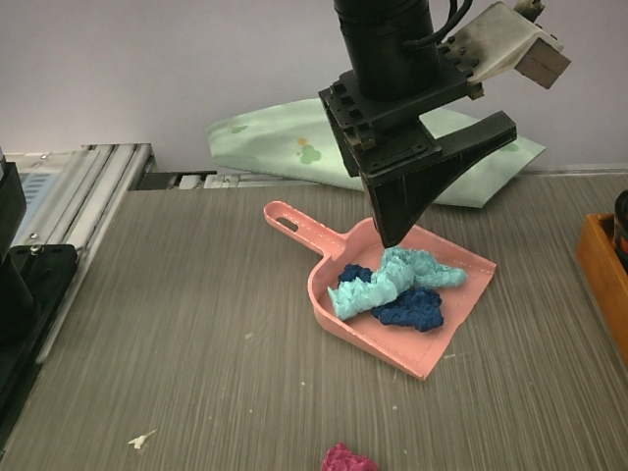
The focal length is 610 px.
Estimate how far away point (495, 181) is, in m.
0.632
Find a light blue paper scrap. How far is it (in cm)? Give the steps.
Pixel: (348, 305)
Edges: (333, 306), (413, 269)
Size in pixels = √((413 - 333)² + (306 - 269)²) = 88 px
Actual size ≈ 7.5 cm
Distance = focal length × actual size / size in pixels = 610 × 7.5 / 88 = 52.0 cm
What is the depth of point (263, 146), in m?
0.686
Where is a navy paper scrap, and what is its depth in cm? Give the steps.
Pixel: (405, 314)
Edges: (378, 319), (440, 305)
Size in pixels = √((440 - 378)² + (319 - 305)²) = 64 px
Actual size ≈ 5.5 cm
Distance = focal length × actual size / size in pixels = 610 × 5.5 / 64 = 52.4 cm
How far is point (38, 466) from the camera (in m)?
0.439
